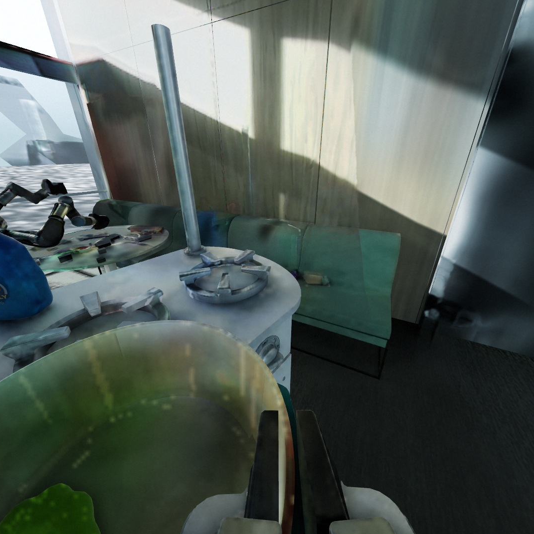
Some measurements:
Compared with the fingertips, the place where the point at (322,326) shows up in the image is higher.
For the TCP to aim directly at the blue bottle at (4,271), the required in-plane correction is 304 mm to the left and 62 mm up.
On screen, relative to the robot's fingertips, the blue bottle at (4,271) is higher.
